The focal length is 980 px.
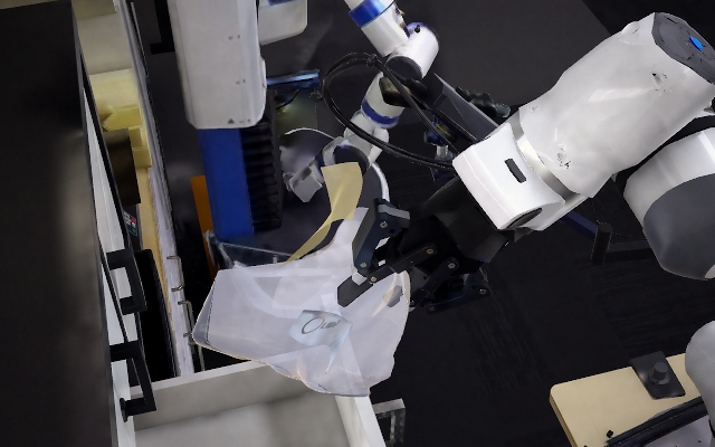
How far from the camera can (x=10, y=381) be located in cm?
77.4

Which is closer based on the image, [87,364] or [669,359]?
[87,364]

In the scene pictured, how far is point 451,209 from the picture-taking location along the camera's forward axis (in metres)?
0.774

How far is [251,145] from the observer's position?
253.8 cm

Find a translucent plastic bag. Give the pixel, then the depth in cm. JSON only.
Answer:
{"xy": [240, 324], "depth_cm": 89.1}

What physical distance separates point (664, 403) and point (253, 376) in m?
0.899

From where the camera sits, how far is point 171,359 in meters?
1.303

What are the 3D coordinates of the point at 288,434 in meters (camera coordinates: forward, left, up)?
(1.135, 0.080, -0.245)

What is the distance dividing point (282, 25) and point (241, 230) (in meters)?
0.616

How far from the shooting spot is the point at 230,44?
2.272 metres

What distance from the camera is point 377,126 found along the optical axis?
2626 millimetres

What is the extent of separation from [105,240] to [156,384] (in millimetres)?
174

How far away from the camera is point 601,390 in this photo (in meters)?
1.749

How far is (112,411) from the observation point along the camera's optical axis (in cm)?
77.0

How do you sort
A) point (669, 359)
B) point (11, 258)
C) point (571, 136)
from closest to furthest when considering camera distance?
point (571, 136) < point (11, 258) < point (669, 359)

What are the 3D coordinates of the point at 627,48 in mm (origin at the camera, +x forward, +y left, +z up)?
(686, -190, 123)

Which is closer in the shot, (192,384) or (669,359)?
(192,384)

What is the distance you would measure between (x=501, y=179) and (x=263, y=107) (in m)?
1.838
